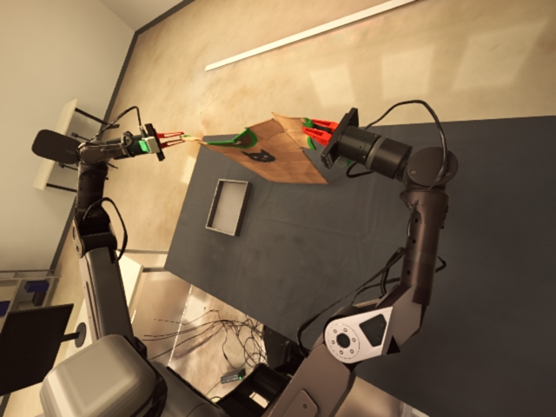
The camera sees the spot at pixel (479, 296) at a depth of 57.0 centimetres.
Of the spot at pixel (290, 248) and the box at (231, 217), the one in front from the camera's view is the spot at pixel (290, 248).
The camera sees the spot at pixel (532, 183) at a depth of 56.7 centimetres.
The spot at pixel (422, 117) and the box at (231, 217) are 163.7 centimetres apart.
